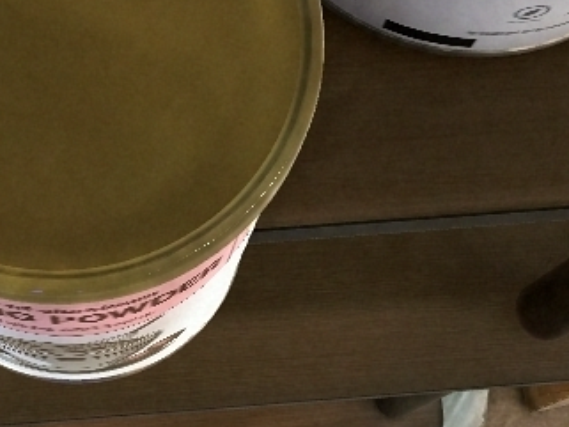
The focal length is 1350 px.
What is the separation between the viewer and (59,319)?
0.192 meters

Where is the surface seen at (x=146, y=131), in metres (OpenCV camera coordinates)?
(-0.018, -0.010, 0.173)

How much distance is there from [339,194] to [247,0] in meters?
0.105

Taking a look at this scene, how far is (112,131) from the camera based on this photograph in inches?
6.77

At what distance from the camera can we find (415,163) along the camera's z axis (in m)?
0.284

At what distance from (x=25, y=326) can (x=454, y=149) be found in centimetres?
11.7

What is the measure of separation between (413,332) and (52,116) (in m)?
0.476

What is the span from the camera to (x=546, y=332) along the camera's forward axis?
2.042 feet

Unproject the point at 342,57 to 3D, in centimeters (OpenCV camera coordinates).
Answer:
(1.2, -3.3, 28.8)

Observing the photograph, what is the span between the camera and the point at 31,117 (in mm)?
171

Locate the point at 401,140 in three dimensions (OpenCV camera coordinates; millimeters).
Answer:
(24, -15, 285)

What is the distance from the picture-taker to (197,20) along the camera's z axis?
0.581 feet

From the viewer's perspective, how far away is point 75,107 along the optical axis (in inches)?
6.78

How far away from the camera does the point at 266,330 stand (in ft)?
2.054

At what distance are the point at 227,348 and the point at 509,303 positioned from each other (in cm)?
13.5

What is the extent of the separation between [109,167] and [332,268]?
1.540ft

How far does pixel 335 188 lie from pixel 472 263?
37.5 centimetres

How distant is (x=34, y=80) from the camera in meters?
0.172
